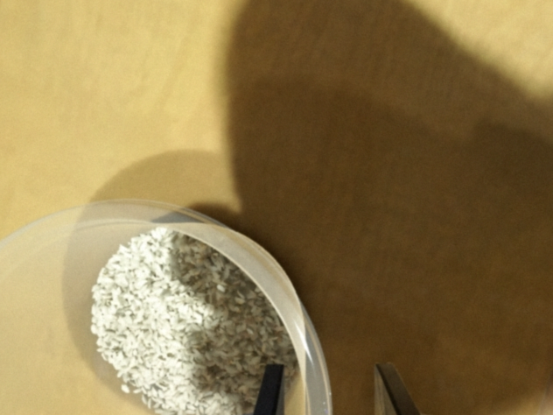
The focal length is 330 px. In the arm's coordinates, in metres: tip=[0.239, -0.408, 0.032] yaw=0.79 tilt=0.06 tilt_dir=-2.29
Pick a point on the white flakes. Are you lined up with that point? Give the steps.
White flakes: at (124, 298)
Going straight down, the gripper lands at: (329, 332)
Error right in the image ≈ -0.105 m
Error up in the image ≈ 0.020 m
Image right, in the arm's axes = (cos(yaw), sin(yaw)) = (cos(0.79), sin(0.79)) = (0.704, 0.710)
Image up, in the arm's axes = (-sin(yaw), cos(yaw)) = (-0.710, 0.704)
Move = error right * image right + error up * image up = -0.105 * (0.704, 0.710) + 0.020 * (-0.710, 0.704) = (-0.088, -0.060) m
New position = tip + move = (0.239, -0.408) + (-0.088, -0.060) = (0.151, -0.468) m
Distance to move = sqrt((-0.088)^2 + (-0.060)^2) = 0.107 m
Lined up (within 0.02 m)? 0.107 >= 0.02, so no
